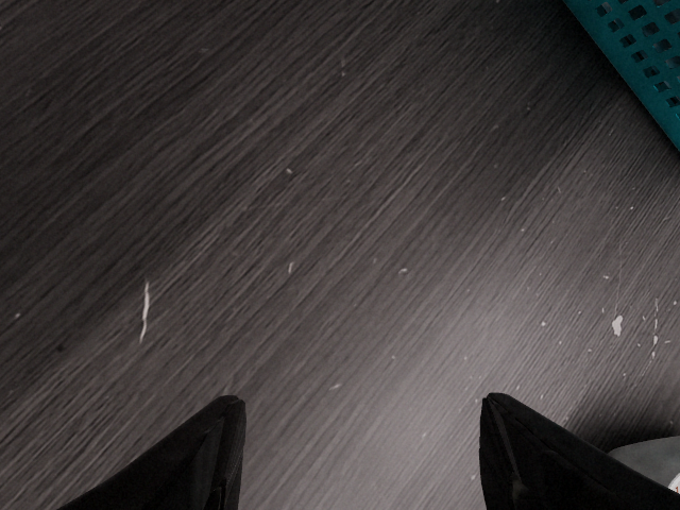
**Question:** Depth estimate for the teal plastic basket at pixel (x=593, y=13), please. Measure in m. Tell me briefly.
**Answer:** Measured from the camera, the teal plastic basket at pixel (x=593, y=13) is 0.234 m away.

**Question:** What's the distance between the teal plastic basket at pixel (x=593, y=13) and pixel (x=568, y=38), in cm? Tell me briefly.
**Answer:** The teal plastic basket at pixel (x=593, y=13) and pixel (x=568, y=38) are 1.7 cm apart.

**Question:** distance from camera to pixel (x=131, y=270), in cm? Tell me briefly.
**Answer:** Pixel (x=131, y=270) has a depth from the camera of 17.4 cm.

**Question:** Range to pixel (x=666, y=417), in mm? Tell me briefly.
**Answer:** From the lens, pixel (x=666, y=417) is about 248 mm away.

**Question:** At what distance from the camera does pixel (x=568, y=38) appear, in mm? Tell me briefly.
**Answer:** Along the camera's viewing axis, pixel (x=568, y=38) is 249 mm out.

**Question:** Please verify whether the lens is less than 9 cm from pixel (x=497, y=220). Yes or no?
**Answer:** no

